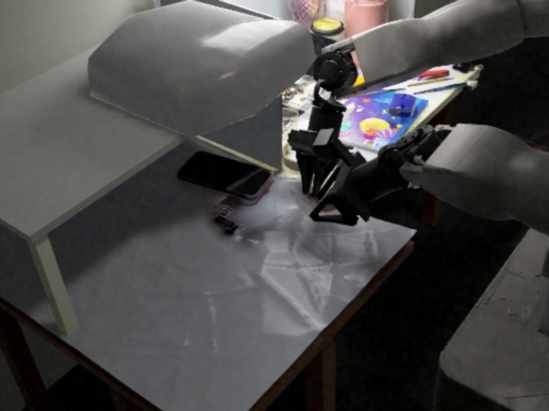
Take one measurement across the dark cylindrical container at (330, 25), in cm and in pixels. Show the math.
Actual size ~ 5.9 cm
Opposite edges: (313, 25), (340, 25)
Size in the image = 340 - 313 = 27 px
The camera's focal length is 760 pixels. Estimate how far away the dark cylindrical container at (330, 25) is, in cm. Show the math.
Distance from the camera = focal length * actual size / size in the image = 760 * 5.9 / 27 = 166.1 cm
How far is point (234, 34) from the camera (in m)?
1.15
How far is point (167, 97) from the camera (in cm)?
109.7
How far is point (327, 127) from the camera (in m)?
1.30
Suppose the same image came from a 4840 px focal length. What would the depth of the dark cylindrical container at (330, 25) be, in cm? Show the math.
Distance from the camera = focal length * actual size / size in the image = 4840 * 5.9 / 27 = 1057.6 cm
